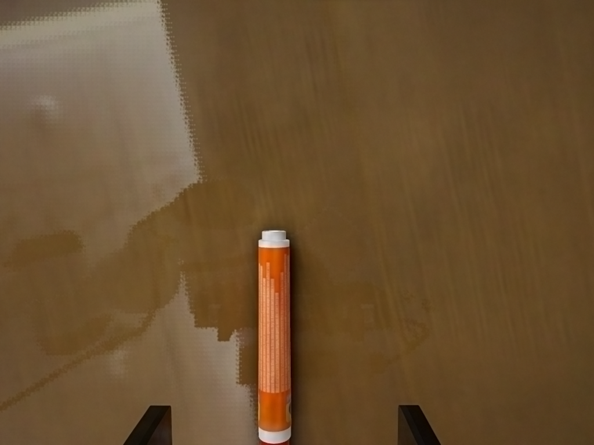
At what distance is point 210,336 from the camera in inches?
9.83

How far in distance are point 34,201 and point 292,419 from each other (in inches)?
7.00

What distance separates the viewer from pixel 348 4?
240mm

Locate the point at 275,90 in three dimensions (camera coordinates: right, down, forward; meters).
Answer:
(-0.011, -0.068, 0.243)

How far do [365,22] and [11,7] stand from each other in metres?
0.181

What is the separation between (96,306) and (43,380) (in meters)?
0.050

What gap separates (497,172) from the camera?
0.245m

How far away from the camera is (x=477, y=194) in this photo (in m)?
0.245

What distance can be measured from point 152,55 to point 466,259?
0.635 feet

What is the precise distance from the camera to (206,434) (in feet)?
0.828

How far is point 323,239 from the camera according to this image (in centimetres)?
24.7

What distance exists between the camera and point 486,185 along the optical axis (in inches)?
9.65

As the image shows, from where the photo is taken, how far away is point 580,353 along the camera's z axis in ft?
0.819

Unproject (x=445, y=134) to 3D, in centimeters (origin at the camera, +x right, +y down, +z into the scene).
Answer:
(7.6, -4.5, 24.4)
